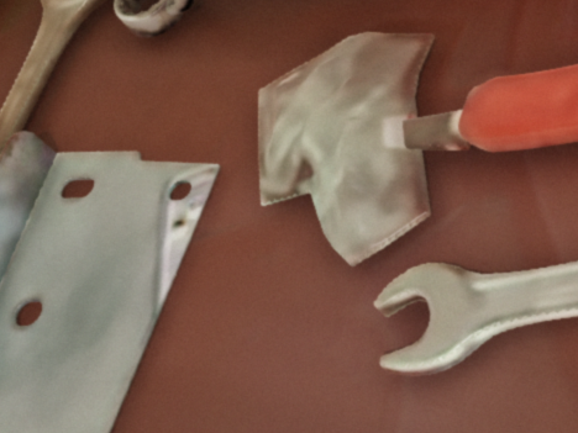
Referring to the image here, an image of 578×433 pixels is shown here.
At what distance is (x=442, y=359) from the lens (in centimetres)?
26.3

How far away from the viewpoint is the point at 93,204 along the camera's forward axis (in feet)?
1.113

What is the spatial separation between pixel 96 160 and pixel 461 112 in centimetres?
9.8

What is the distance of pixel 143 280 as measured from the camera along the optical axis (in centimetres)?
31.7

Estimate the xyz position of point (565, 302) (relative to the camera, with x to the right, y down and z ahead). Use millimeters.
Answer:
(48, 15, 256)

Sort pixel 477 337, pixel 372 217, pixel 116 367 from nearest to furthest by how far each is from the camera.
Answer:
pixel 477 337 → pixel 372 217 → pixel 116 367

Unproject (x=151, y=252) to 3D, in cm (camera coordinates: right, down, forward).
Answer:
(-3.0, 0.8, 32.1)

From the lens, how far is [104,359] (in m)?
0.311

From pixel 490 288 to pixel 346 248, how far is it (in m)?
0.035

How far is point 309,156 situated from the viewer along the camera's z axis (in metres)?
0.303

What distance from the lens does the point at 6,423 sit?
0.316 meters

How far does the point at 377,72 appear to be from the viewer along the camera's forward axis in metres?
0.307

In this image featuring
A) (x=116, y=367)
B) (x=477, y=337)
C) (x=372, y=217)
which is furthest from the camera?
(x=116, y=367)

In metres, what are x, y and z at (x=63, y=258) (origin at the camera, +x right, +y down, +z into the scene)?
(-0.051, 0.009, 0.335)

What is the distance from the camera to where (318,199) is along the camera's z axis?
11.79 inches

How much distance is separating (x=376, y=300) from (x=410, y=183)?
1.01 inches

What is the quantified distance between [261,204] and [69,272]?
0.166 ft

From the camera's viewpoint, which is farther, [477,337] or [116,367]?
[116,367]

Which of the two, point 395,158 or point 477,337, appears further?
point 395,158

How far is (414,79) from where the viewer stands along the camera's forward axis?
30.4 centimetres

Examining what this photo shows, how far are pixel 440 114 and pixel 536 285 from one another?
4.6cm

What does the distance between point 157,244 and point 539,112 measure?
9.2cm

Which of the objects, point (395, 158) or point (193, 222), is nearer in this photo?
point (395, 158)
